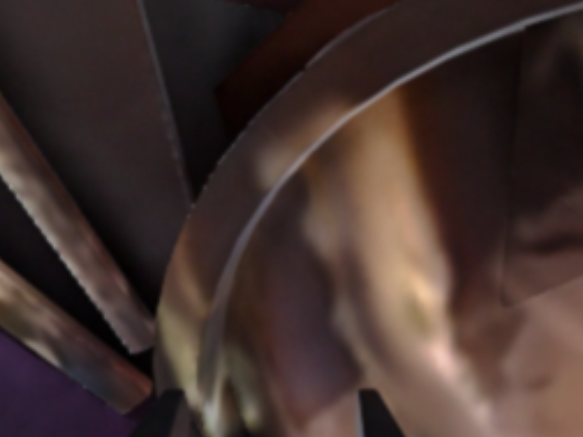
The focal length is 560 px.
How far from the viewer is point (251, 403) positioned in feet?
0.57

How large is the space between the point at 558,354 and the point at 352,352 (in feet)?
0.19

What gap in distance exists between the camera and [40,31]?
0.18 meters

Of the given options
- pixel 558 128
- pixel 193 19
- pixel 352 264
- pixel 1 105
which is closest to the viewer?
pixel 558 128

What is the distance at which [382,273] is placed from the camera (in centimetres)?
14.9

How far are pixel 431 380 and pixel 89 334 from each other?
0.13 meters

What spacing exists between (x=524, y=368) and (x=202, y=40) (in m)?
0.29

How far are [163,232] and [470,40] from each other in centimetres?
13.0

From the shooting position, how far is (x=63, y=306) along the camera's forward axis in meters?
0.21

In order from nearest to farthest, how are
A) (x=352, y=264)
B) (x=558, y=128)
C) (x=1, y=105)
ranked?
(x=558, y=128) → (x=352, y=264) → (x=1, y=105)

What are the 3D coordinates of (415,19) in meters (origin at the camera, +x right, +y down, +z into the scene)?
(0.025, -0.039, 0.118)

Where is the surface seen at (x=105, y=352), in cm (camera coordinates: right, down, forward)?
(-7.2, 5.3, 21.3)

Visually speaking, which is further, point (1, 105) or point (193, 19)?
point (193, 19)

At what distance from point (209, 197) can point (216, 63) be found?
274 mm

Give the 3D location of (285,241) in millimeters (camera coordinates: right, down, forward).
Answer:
(-1, 7, 154)

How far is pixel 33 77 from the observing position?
0.19 m

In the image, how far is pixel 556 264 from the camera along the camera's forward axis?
140 mm

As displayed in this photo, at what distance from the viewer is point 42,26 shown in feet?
0.60

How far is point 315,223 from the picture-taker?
0.495ft

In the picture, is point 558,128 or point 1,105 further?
point 1,105

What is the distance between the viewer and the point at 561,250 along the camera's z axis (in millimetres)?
138

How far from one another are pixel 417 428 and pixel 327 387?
0.03m

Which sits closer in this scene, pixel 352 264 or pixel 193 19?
pixel 352 264
